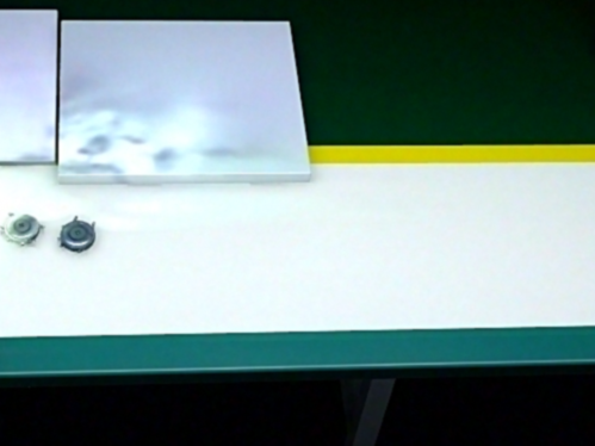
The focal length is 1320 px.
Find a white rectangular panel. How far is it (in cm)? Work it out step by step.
Location: (149, 95)
Opposite edges: (59, 102), (301, 102)
Span in the image = 301 - 59 = 242 px
Actual span ≈ 38.0 cm
Depth = focal length × actual span / span in the image = 1320 × 38.0 / 242 = 207.3 cm
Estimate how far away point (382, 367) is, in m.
1.802
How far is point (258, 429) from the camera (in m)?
2.557
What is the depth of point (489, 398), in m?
2.644
